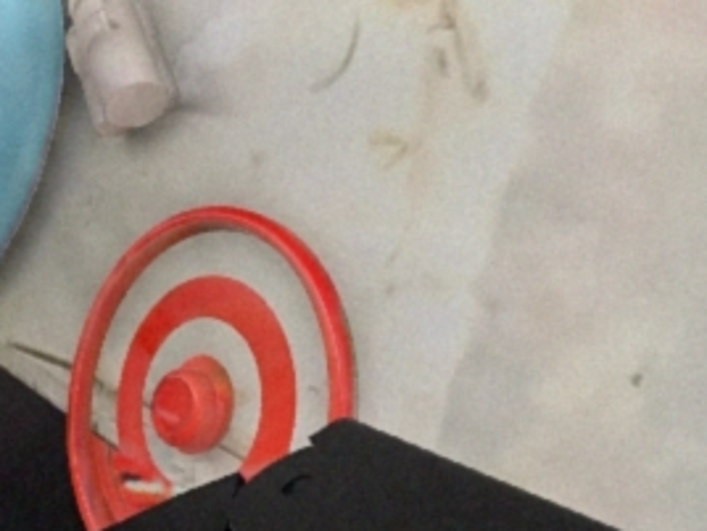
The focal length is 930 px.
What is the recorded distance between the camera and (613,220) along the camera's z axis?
20.5 centimetres

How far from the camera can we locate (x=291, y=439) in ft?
0.806

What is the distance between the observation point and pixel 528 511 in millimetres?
53

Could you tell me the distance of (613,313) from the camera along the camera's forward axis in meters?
0.201

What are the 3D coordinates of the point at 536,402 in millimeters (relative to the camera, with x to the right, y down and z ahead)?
(37, 29, 208)

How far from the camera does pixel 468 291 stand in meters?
0.222

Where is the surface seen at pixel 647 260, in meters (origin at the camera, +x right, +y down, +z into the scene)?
(0.057, -0.001, 0.199)

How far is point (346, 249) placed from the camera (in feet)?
0.806

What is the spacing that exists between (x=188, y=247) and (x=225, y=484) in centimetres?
21.5

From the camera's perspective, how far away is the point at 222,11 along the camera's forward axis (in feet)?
0.960

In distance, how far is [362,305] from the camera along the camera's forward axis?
239mm

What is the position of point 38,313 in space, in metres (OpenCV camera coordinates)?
(-0.116, 0.018, 0.328)

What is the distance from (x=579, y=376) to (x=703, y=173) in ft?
0.152

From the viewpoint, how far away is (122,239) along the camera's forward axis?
304 mm
